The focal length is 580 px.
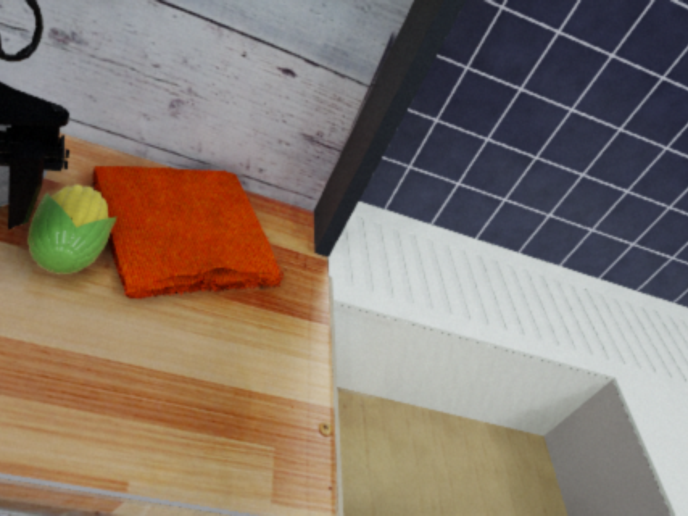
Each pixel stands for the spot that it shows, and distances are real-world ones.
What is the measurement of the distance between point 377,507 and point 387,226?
0.221 metres

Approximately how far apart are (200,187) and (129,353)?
148mm

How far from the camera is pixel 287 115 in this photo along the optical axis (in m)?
0.416

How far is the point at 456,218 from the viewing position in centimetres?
52.7

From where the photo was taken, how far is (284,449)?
12.32 inches

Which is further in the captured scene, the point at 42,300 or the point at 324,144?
the point at 324,144

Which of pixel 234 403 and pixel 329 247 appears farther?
pixel 329 247

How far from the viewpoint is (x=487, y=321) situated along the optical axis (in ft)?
1.523

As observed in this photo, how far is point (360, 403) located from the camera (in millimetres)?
479

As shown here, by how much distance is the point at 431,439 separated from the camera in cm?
48.2

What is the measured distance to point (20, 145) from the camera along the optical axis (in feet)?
0.846

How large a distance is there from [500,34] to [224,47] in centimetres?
19.3

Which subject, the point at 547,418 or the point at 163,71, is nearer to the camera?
the point at 163,71

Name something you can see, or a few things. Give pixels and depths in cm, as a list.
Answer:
- orange cloth (173, 226): 38.1 cm

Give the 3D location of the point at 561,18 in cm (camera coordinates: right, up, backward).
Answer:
(15.0, 16.6, -41.0)

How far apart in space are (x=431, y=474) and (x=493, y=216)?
227 millimetres

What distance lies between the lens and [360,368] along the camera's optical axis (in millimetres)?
466

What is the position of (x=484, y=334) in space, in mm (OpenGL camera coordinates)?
(107, -58, -450)
